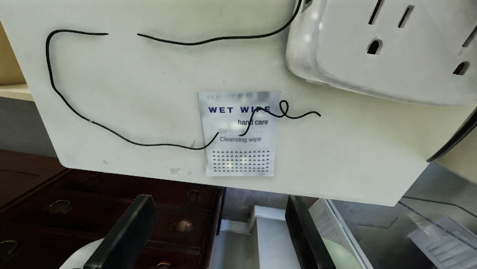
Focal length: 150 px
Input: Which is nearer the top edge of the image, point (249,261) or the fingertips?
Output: The fingertips are nearer the top of the image than point (249,261).
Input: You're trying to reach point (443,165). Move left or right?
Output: Right.
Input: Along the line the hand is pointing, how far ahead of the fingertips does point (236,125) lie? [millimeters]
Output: About 35 mm, forward only.
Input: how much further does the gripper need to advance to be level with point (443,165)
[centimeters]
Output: Around 5.5 cm to go.
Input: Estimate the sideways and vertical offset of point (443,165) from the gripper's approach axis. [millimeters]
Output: It's 238 mm to the right and 18 mm down.
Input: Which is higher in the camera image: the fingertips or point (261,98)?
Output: Point (261,98) is higher in the camera image.
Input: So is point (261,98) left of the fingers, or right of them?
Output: Right, no doubt.
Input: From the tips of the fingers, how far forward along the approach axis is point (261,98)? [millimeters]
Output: Estimated 37 mm.
